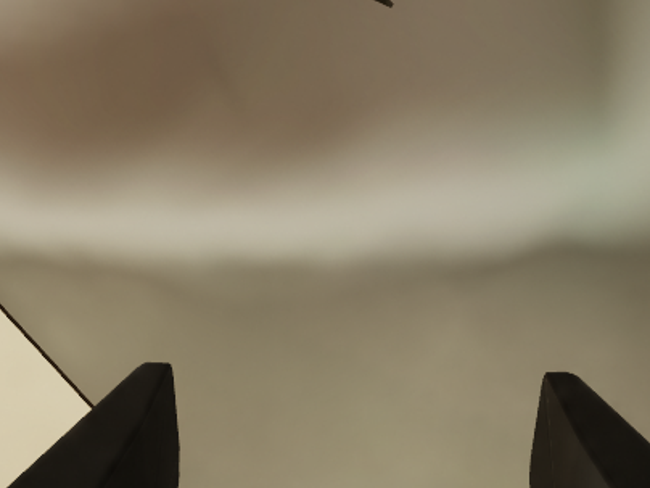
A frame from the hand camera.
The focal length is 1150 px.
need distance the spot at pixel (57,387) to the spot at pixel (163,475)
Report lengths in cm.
around 135.2 cm
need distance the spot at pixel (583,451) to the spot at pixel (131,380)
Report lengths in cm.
around 4.1 cm
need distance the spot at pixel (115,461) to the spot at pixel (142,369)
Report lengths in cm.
around 2.2 cm
